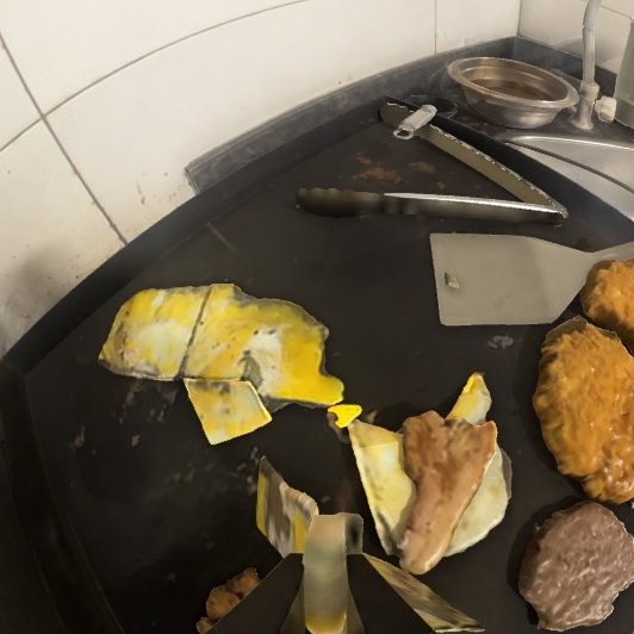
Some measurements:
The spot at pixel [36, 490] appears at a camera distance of 23.6 cm.
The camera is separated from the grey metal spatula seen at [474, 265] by 31.4 cm.
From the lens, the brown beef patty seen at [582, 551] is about 16.0 cm away.
